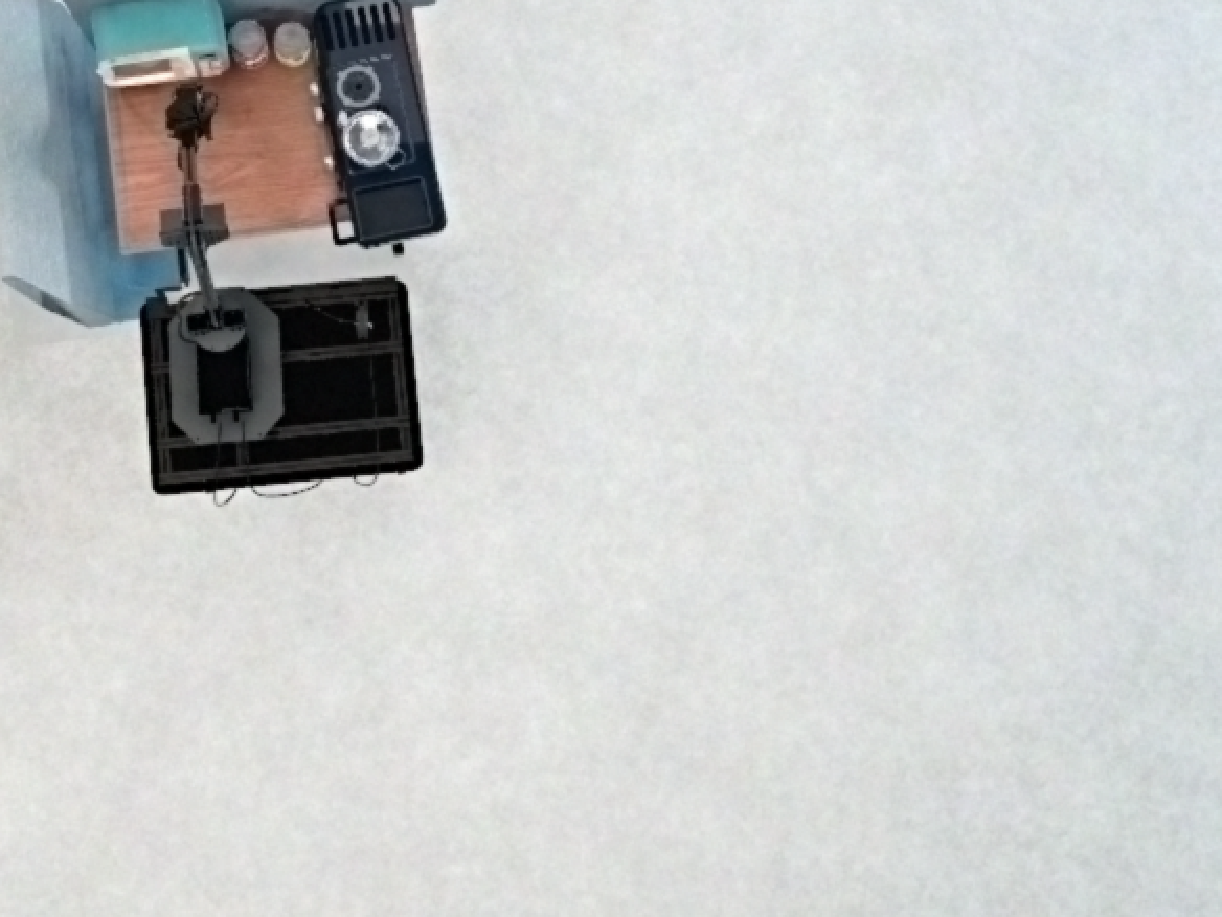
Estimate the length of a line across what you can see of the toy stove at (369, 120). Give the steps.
True size ≈ 17.8 cm
Edges: (328, 129), (424, 110)
Size in the image = √((424 − 328)² + (129 − 110)²) = 98 px
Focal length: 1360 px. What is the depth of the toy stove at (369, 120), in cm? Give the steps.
Distance from the camera = focal length × true size / size in the image = 1360 × 17.8 / 98 = 247.0 cm
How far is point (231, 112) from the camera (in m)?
2.504
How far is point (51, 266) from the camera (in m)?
2.377
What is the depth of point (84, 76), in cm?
272.4
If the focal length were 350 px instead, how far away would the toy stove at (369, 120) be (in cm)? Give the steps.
Distance from the camera = focal length × true size / size in the image = 350 × 17.8 / 98 = 63.6 cm
